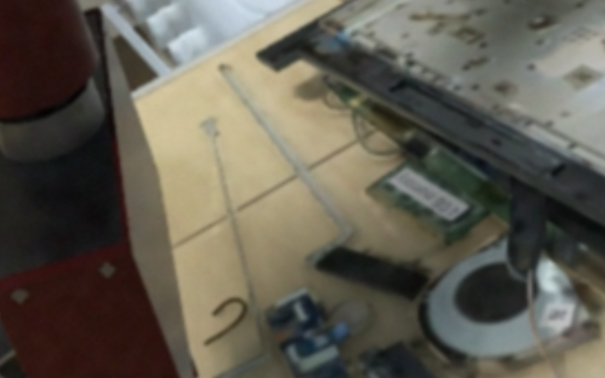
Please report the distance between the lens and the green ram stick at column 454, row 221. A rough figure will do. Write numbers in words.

Sixty-four centimetres.

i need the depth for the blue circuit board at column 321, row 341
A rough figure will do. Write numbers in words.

Sixty-one centimetres.

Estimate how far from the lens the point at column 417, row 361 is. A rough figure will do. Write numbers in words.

Fifty-eight centimetres.

